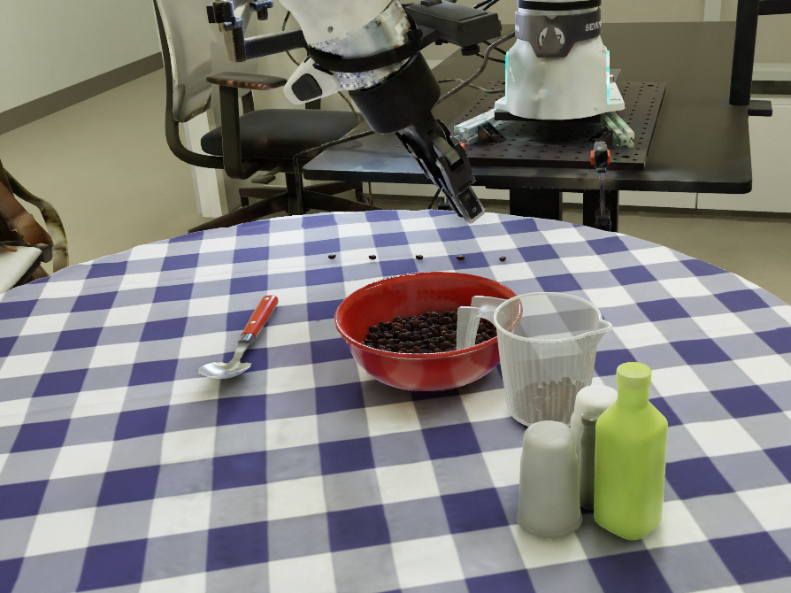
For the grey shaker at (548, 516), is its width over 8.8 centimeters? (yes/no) no
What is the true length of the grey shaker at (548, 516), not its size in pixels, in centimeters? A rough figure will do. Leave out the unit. 8
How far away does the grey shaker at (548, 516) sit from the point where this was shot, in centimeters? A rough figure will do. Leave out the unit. 62
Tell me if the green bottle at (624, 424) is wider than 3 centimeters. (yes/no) yes
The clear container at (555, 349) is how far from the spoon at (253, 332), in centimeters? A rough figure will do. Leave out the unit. 33
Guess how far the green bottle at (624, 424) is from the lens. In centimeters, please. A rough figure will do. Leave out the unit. 58
